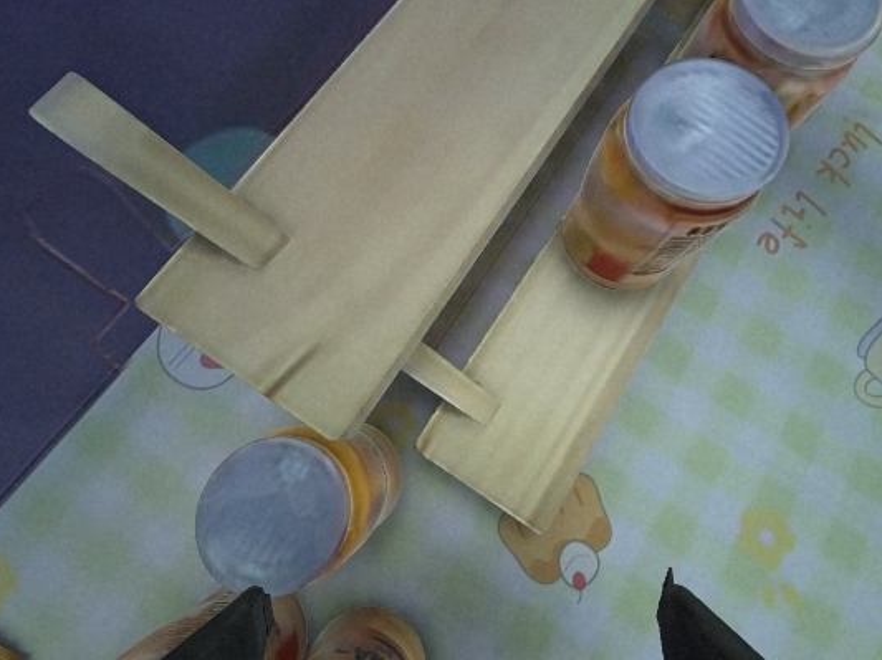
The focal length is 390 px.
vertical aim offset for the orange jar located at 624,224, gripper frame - up 7.6 cm
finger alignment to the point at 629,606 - right 8.6 cm; down 13.5 cm
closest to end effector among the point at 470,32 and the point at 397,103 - the point at 397,103
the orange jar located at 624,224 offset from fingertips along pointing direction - 9.9 cm
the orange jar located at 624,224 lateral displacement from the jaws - right 5.9 cm
